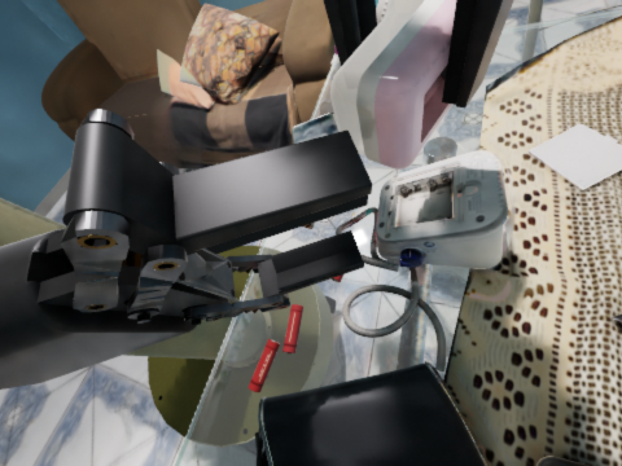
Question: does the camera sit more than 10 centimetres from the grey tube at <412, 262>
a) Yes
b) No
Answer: a

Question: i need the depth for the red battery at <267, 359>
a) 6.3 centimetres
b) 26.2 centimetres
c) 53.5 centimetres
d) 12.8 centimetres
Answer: b

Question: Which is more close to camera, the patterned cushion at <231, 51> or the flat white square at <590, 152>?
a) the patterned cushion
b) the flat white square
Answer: b

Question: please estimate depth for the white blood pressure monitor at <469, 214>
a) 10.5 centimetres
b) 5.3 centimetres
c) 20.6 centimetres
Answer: c

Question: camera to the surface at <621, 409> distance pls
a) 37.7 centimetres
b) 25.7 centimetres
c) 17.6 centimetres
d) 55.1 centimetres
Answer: c

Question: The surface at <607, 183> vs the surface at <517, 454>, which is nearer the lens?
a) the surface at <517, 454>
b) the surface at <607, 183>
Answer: a

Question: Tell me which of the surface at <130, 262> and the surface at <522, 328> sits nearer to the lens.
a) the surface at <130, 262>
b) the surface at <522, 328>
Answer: a

